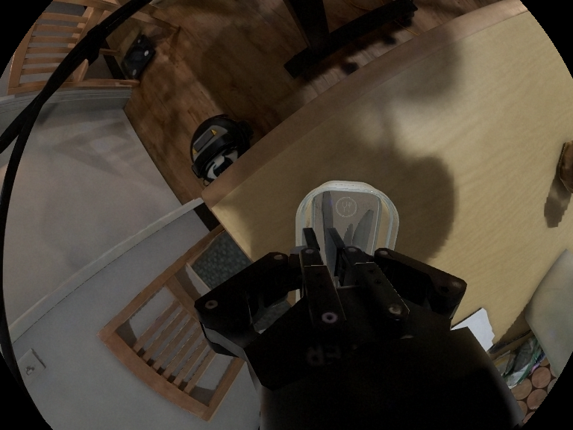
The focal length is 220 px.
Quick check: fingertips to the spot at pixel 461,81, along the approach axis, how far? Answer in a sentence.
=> Counting only the direction the gripper points, the spot at pixel 461,81 is ahead of the jaw tips by 0.7cm.
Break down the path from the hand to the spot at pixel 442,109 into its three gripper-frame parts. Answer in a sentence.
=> Relative to the jaws and in their own frame, the spot at pixel 442,109 is 12.2cm right, 11.8cm up and 1.6cm forward.
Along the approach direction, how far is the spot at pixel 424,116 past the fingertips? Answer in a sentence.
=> Only counting the approach direction, the spot at pixel 424,116 is forward of the fingertip plane by 2.2cm.
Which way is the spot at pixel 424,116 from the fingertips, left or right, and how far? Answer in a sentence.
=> Relative to the jaws, the side-to-side position of the spot at pixel 424,116 is 10.2cm right.
